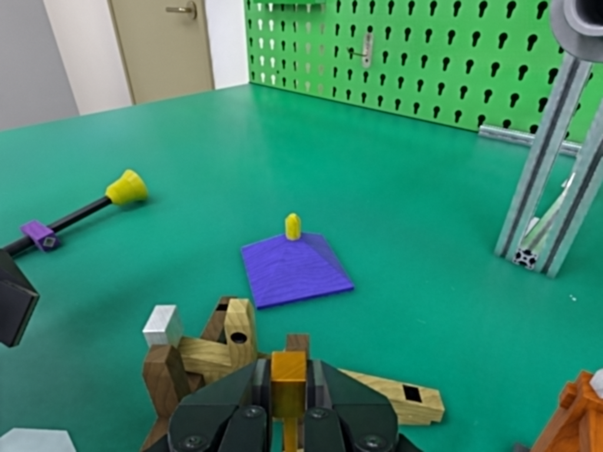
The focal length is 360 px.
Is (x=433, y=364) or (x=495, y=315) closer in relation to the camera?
(x=433, y=364)

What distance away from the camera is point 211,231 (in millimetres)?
443

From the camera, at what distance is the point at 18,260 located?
15.57 inches

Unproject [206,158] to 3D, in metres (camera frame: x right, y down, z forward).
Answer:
(-0.171, -0.122, 0.650)

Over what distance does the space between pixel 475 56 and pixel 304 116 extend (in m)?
0.379

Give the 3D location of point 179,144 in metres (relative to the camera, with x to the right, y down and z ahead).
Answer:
(-0.239, -0.161, 0.712)

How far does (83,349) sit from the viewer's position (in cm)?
29.4

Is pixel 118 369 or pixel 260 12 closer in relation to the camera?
pixel 118 369

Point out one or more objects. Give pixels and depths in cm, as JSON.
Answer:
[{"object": "white bar", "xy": [161, 328], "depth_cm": 19.6}, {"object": "square pyramid", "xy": [321, 273], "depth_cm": 34.7}, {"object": "metal stand", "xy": [580, 20], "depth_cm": 18.2}]

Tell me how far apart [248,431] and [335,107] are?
949 millimetres

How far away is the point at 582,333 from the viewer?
0.308 m

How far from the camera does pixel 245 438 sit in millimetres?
72

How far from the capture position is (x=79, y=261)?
15.48 inches

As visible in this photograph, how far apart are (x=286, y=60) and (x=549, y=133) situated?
89.1cm

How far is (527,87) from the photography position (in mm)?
677

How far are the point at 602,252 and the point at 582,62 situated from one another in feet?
0.753

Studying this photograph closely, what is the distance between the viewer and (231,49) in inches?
60.86

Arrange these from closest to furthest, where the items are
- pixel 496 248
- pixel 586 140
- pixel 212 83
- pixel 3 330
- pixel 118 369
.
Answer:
1. pixel 3 330
2. pixel 118 369
3. pixel 496 248
4. pixel 586 140
5. pixel 212 83
